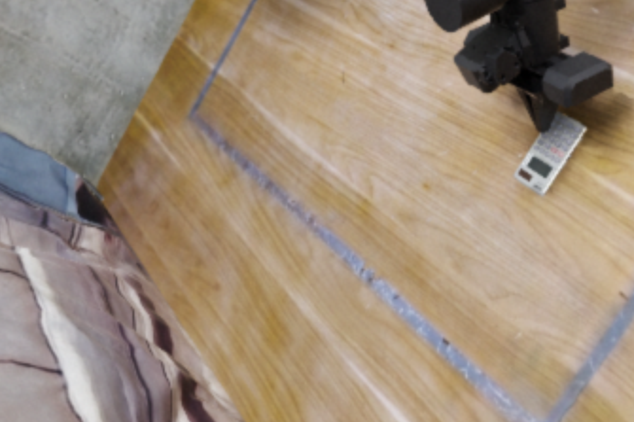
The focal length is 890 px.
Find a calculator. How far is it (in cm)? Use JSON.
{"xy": [540, 180], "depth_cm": 97.4}
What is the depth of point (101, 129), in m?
1.777
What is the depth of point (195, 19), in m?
1.705
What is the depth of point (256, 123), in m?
1.439
